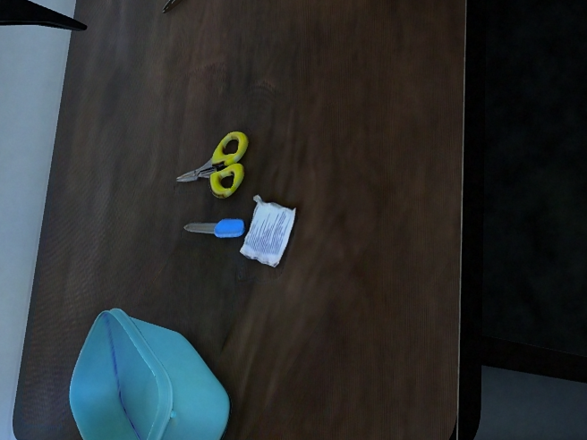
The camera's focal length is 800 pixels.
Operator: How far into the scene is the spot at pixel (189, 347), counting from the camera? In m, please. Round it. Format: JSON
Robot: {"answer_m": 0.61}
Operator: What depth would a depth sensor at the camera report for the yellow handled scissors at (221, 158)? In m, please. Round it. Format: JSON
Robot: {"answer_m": 0.64}
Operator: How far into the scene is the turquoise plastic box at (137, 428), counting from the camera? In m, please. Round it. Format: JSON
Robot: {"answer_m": 0.62}
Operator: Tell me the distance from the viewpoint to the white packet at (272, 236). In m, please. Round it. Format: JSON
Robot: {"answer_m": 0.56}
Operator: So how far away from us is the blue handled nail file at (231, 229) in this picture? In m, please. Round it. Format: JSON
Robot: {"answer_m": 0.61}
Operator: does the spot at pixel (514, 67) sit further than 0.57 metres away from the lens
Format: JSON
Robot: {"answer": true}
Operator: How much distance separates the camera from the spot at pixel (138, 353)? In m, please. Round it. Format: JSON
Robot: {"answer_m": 0.64}
